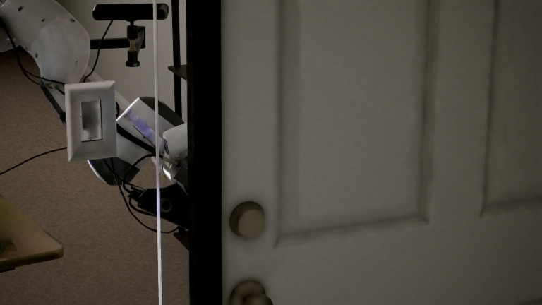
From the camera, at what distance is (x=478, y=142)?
2015 mm

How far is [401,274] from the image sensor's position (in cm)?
202.9

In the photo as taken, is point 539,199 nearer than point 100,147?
No

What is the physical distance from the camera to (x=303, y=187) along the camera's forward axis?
1.904 m

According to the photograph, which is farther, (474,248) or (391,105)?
(474,248)

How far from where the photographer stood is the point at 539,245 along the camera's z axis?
213.0 centimetres

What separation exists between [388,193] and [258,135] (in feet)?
0.898

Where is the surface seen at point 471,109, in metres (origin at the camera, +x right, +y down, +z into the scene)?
(0.349, -0.075, 1.990)

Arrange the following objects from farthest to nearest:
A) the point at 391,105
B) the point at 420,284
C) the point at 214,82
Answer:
the point at 420,284
the point at 391,105
the point at 214,82

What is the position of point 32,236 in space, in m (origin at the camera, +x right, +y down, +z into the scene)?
(-0.554, 0.194, 2.656)

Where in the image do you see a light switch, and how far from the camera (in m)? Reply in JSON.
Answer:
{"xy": [85, 145], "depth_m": 1.791}

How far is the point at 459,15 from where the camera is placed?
1928mm

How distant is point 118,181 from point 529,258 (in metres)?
0.775

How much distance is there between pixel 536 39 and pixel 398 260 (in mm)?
455

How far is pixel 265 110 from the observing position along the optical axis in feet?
6.034

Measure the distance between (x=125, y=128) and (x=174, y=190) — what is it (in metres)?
0.146

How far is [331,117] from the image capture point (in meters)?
1.888

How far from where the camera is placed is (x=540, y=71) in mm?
2023
